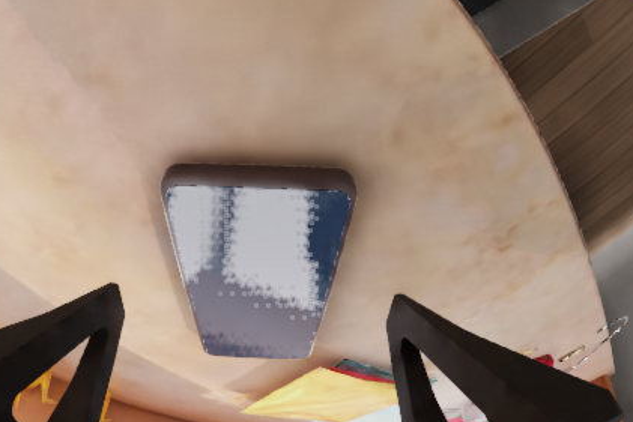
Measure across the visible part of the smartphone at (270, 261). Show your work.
Actual size ≈ 7.6 cm
Endpoints: (175, 258), (339, 264)
Size in pixels = √((339 - 175)² + (264 - 258)²) = 164 px
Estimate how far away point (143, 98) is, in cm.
12.2
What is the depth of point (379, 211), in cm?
15.8
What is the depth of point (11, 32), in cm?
10.1
